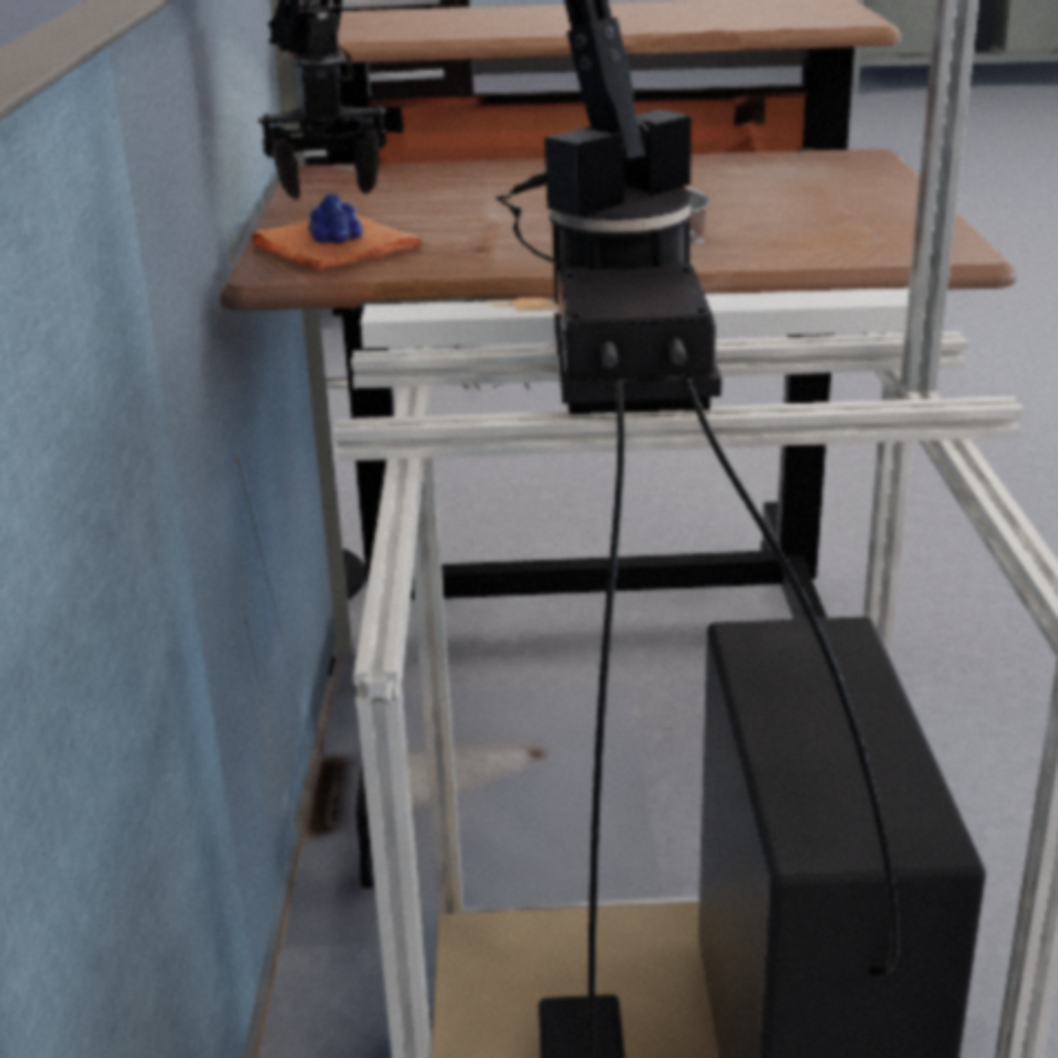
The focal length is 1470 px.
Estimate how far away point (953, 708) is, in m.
1.730
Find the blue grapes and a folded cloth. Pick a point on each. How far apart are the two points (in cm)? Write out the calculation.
Blue grapes: pixel (327, 217), depth ≈ 122.9 cm
Folded cloth: pixel (285, 239), depth ≈ 124.4 cm
Difference across the image ≈ 4.1 cm
Depth difference = 124.4 − 122.9 = 1.5 cm
Straight-line distance = √(difference across the image² + depth difference²) = √(4.1² + 1.5²) = 4.4 cm
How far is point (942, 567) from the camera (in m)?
2.028
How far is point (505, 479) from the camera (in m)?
2.294
